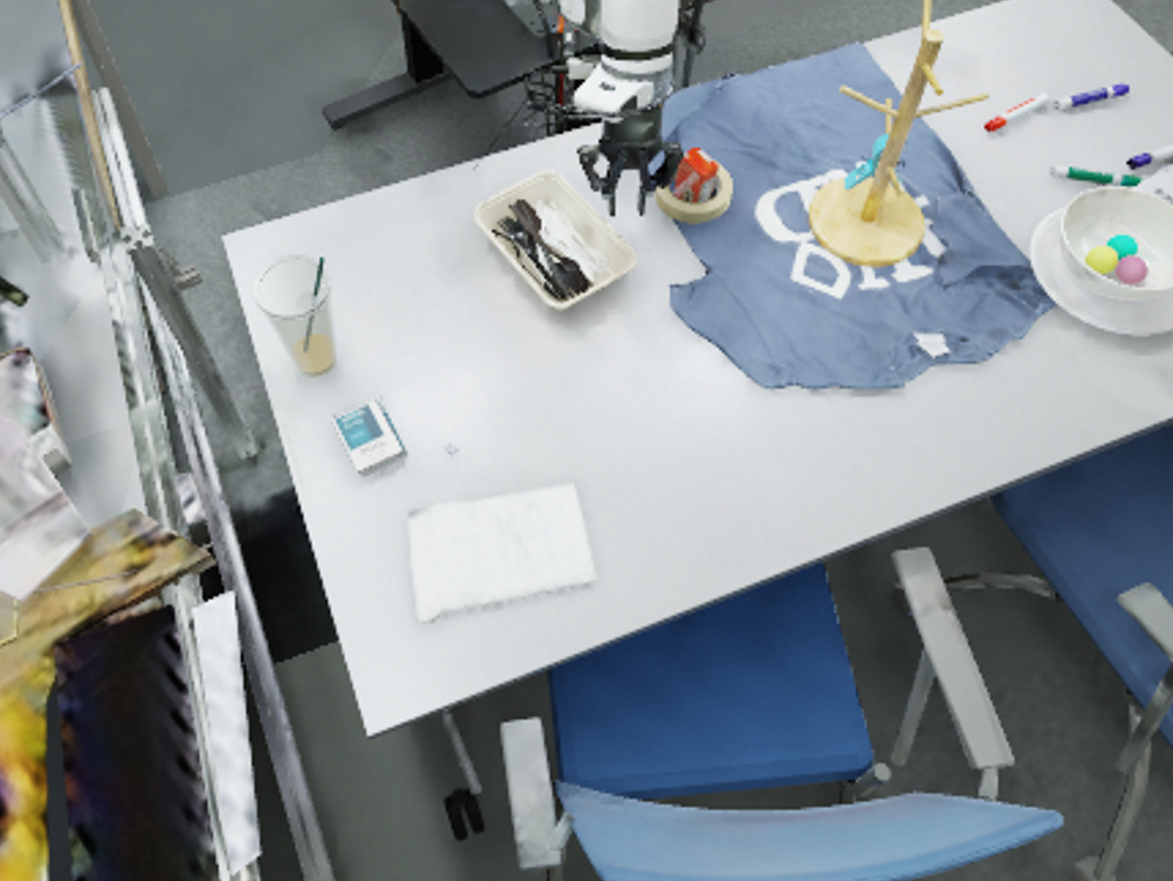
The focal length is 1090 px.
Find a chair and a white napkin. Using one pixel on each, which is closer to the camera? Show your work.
Chair: at (657, 704), depth: about 148.8 cm
White napkin: at (548, 540), depth: about 131.8 cm
Comparison: 131.8 < 148.8
Answer: white napkin
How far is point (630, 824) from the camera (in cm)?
119.8
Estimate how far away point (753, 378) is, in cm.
143.9
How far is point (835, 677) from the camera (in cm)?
150.2
